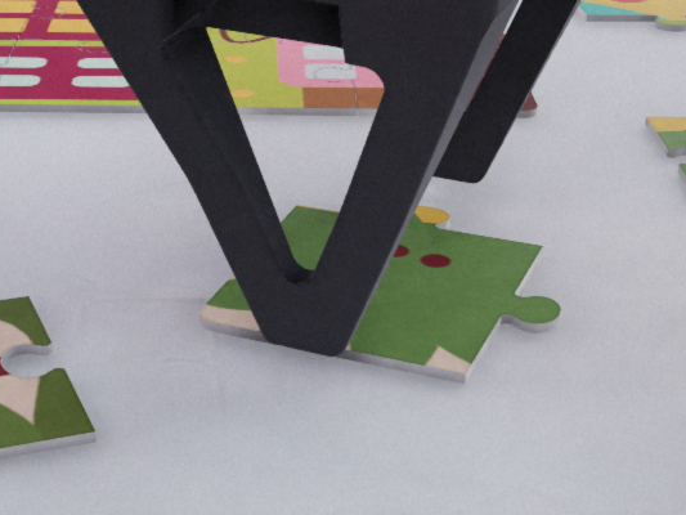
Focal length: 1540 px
<question>So how far away from us is the point at 246,93 in this picture?
(A) 39.2 cm (B) 9.0 cm (C) 14.7 cm (D) 24.0 cm</question>
<answer>(A)</answer>
<question>Looking at this photo, what's the depth of the point at 232,186?
(A) 87.6 cm (B) 25.0 cm (C) 46.8 cm</question>
<answer>(B)</answer>
<question>What's the distance from my viewpoint to the point at 400,300?
(A) 52.4 cm (B) 94.3 cm (C) 29.1 cm (D) 169.8 cm</question>
<answer>(C)</answer>
<question>From this vantage point, how far off is the point at 125,30?
(A) 83.2 cm (B) 12.3 cm (C) 44.0 cm (D) 23.3 cm</question>
<answer>(D)</answer>
<question>Measure the straight-line distance from the point at 454,337 to the point at 232,186.
(A) 3.6 cm (B) 5.5 cm</question>
<answer>(B)</answer>
<question>What depth would a depth sensor at the camera report for the point at 322,282?
(A) 25.5 cm (B) 53.5 cm</question>
<answer>(A)</answer>
